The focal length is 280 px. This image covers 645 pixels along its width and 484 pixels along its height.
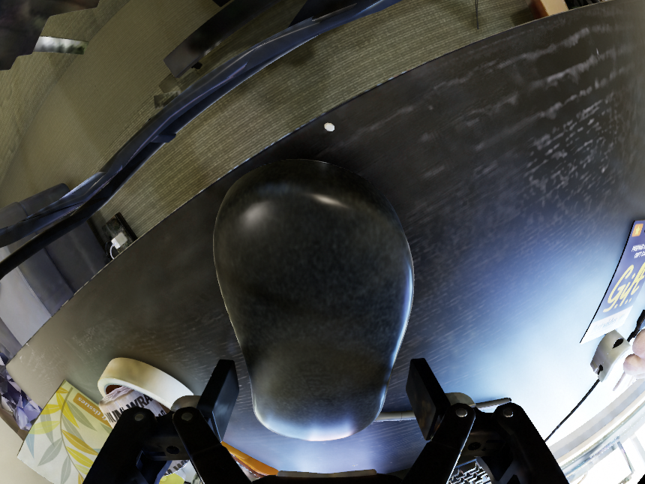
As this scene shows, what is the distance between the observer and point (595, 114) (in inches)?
3.91

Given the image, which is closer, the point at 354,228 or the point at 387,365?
the point at 354,228

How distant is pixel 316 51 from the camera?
67.5 cm

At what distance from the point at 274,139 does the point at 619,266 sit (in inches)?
32.45

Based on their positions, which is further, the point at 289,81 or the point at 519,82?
the point at 289,81

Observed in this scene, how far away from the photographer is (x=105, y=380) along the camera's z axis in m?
0.163

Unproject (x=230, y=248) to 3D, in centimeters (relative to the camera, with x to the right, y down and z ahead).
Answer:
(-2.9, 0.2, 8.8)

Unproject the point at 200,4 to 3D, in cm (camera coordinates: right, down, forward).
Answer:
(-36.2, -70.3, 58.3)

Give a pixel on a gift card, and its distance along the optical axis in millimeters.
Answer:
(618, 287), 159 millimeters

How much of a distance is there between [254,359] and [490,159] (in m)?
0.139

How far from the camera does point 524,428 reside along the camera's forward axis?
67mm

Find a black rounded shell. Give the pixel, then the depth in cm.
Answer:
[291, 237], 8.3 cm

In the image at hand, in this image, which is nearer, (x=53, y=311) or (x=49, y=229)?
(x=49, y=229)

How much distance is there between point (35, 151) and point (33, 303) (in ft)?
2.293

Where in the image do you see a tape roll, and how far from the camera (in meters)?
[121,371], 0.166 meters

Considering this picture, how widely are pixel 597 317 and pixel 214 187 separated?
1.084 feet

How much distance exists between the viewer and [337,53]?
67.9 cm

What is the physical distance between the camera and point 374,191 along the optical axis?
0.091 metres

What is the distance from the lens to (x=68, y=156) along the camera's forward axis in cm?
77.0

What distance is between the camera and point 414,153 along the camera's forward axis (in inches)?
4.50
